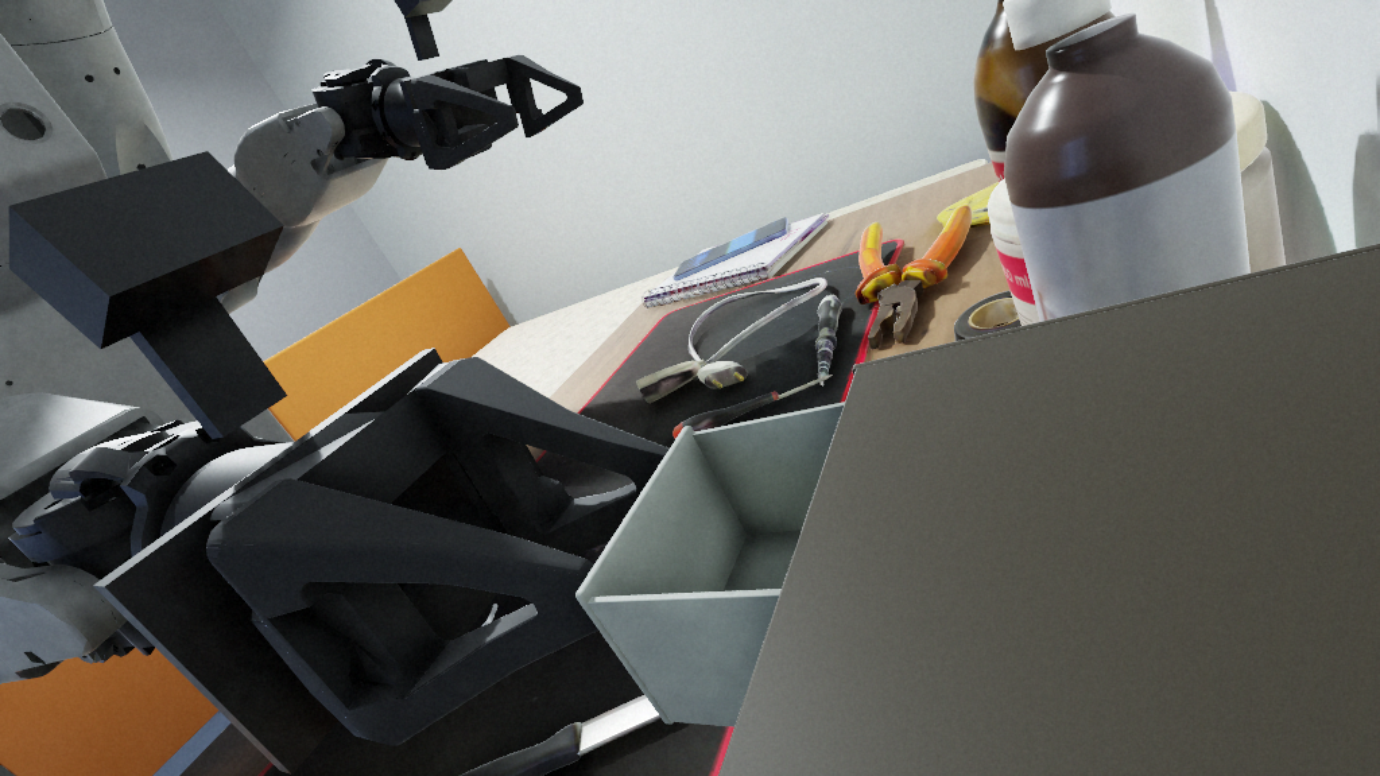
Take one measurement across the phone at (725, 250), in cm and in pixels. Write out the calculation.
Real span ~ 16.7 cm
Opposite edges: (675, 272), (788, 224)
Span in the image = sqrt((788 - 675)**2 + (272 - 224)**2) = 123 px
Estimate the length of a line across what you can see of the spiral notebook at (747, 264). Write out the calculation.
Real span ~ 23.6 cm
Opposite edges: (647, 307), (813, 236)
Span in the image = sqrt((813 - 647)**2 + (307 - 236)**2) = 181 px
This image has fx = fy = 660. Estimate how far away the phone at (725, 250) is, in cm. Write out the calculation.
Distance from the camera = focal length * real span / span in the image = 660 * 16.7 / 123 = 89.6 cm
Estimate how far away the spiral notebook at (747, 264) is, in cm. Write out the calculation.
Distance from the camera = focal length * real span / span in the image = 660 * 23.6 / 181 = 86.1 cm
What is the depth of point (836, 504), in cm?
9.8
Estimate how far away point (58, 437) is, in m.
0.262
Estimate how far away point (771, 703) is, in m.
0.073
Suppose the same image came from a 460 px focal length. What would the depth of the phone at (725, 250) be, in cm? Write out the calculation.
Distance from the camera = focal length * real span / span in the image = 460 * 16.7 / 123 = 62.5 cm
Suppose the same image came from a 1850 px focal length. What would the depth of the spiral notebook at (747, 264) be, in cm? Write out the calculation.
Distance from the camera = focal length * real span / span in the image = 1850 * 23.6 / 181 = 241.2 cm
